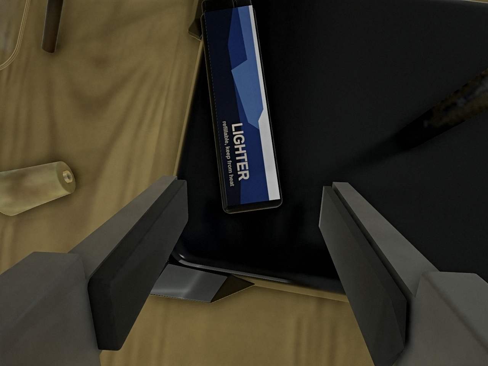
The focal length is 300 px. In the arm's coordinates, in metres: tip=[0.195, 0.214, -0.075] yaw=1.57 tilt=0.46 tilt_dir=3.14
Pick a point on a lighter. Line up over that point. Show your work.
Lighter: at (246, 114)
Where the gripper would land: (253, 206)
Gap right in the image ≈ -0.003 m
Gap up in the image ≈ 0.033 m
Image right, in the arm's axes = (cos(yaw), sin(yaw)) = (cos(1.57), sin(1.57)) = (0.001, 1.000)
Image up, in the arm's axes = (-sin(yaw), cos(yaw)) = (-1.000, 0.001)
Move = gap right * image right + gap up * image up = -0.003 * (0.001, 1.000) + 0.033 * (-1.000, 0.001) = (-0.033, -0.003) m
Target = tip + move = (0.195, 0.214) + (-0.033, -0.003) = (0.162, 0.211) m
Length of the move = sqrt((-0.033)^2 + (-0.003)^2) = 0.033 m
Lined up already (within 0.02 m)? 0.033 >= 0.02, so no
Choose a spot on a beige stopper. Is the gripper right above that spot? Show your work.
Beige stopper: at (27, 185)
Where the gripper would land: (253, 206)
Gap right in the image ≈ -0.095 m
Gap up in the image ≈ 0.006 m
Image right, in the arm's axes = (cos(yaw), sin(yaw)) = (cos(1.57), sin(1.57)) = (0.001, 1.000)
Image up, in the arm's axes = (-sin(yaw), cos(yaw)) = (-1.000, 0.001)
Move = gap right * image right + gap up * image up = -0.095 * (0.001, 1.000) + 0.006 * (-1.000, 0.001) = (-0.006, -0.095) m
Target = tip + move = (0.195, 0.214) + (-0.006, -0.095) = (0.189, 0.119) m
Length of the move = sqrt((-0.006)^2 + (-0.095)^2) = 0.095 m
Lined up (within 0.02 m)? 0.095 >= 0.02, so no
